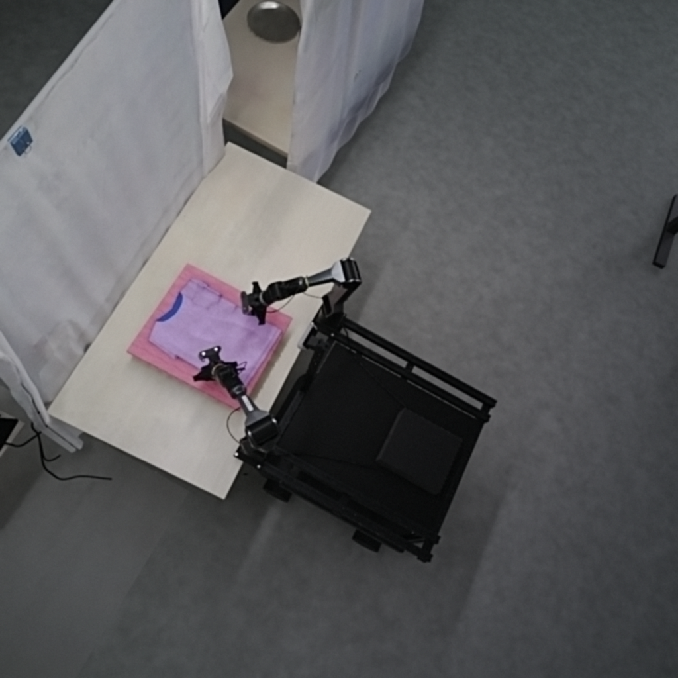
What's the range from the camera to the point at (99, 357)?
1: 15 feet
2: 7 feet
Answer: 2
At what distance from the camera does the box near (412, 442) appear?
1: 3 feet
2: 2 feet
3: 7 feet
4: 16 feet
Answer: 3
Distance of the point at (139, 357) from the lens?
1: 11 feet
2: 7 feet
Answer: 2
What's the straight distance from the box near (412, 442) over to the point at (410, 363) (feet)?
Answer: 1 foot.
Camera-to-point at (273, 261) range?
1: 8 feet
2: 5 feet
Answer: 1
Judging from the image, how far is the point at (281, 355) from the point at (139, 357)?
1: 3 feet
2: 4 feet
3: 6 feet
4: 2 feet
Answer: 4
